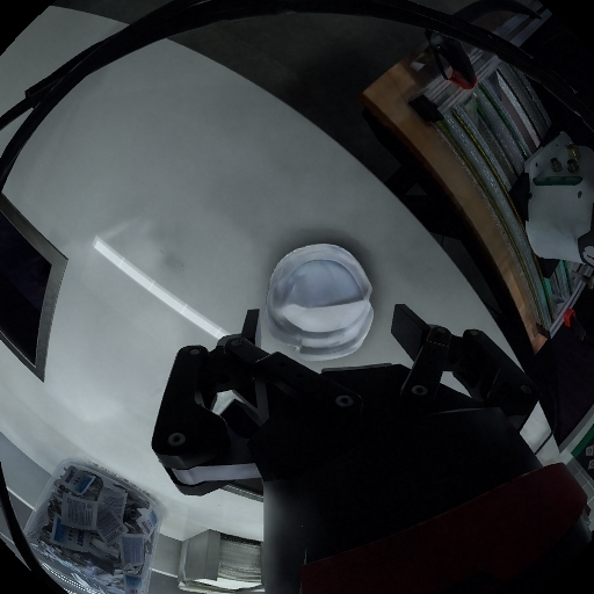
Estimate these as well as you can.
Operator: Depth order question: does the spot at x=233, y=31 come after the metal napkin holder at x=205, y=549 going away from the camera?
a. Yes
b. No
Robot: a.
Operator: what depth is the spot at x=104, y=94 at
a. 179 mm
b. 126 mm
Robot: b.
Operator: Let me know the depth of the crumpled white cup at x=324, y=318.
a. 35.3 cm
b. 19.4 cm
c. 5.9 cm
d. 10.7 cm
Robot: b.
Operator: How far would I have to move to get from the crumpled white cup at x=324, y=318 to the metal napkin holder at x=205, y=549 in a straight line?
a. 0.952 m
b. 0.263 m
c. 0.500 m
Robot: c.
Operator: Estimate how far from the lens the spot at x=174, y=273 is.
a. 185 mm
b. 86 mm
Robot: a.
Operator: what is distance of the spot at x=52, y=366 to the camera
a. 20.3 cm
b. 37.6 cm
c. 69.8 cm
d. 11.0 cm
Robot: a.
